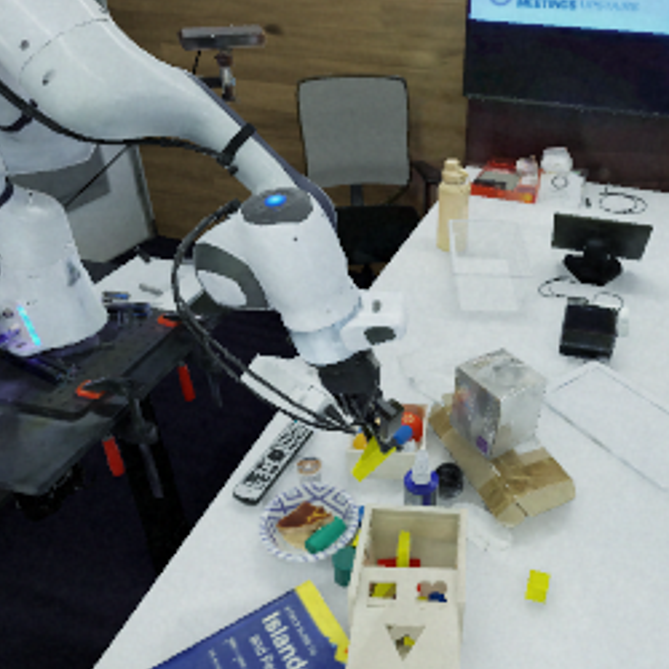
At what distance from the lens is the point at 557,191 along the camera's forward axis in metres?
2.044

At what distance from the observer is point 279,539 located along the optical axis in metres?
0.997

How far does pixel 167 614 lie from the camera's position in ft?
3.016

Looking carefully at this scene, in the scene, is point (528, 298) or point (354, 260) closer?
point (528, 298)

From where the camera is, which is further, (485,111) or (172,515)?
(485,111)

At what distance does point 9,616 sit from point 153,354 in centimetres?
106.8

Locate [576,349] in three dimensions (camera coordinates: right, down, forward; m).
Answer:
(0.549, 0.034, 1.313)

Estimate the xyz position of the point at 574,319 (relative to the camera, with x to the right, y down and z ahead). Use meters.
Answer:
(0.549, -0.033, 1.327)

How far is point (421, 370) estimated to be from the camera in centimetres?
130.9

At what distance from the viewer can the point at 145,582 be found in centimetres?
185.9

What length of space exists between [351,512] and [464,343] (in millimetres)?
561

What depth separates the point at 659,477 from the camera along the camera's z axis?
1005mm

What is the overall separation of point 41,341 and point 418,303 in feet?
2.694

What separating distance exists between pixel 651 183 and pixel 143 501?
1.983 metres

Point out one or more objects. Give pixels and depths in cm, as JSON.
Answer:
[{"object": "brown cardboard", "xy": [544, 480], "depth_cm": 97.7}, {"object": "blue book", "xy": [301, 646], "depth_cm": 80.6}, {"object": "wooden shape sorter cube", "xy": [442, 528], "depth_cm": 85.0}]

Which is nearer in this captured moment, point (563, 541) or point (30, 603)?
point (563, 541)

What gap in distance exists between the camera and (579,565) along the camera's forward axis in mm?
898

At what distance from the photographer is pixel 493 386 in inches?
38.53
